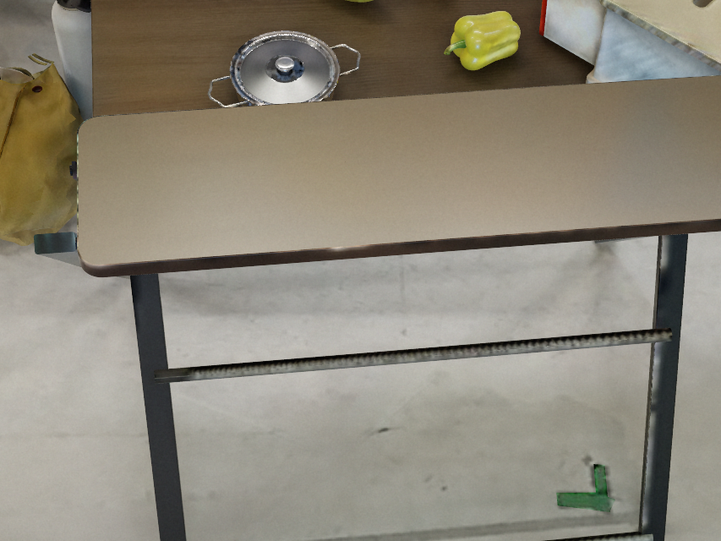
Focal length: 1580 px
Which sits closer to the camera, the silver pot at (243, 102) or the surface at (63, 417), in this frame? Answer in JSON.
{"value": "silver pot at (243, 102)"}
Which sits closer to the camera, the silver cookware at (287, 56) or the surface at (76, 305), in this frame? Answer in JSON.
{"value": "silver cookware at (287, 56)"}
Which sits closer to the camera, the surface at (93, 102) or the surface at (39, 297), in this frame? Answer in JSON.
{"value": "surface at (93, 102)"}
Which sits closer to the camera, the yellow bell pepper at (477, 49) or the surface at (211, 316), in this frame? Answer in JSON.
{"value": "yellow bell pepper at (477, 49)"}
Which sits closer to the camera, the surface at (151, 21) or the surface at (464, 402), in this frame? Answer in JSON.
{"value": "surface at (151, 21)"}
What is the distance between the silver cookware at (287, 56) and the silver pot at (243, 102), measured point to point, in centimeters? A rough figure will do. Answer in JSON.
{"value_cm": 6}
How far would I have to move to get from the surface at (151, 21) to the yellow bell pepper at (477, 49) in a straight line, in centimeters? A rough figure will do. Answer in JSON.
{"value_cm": 31}
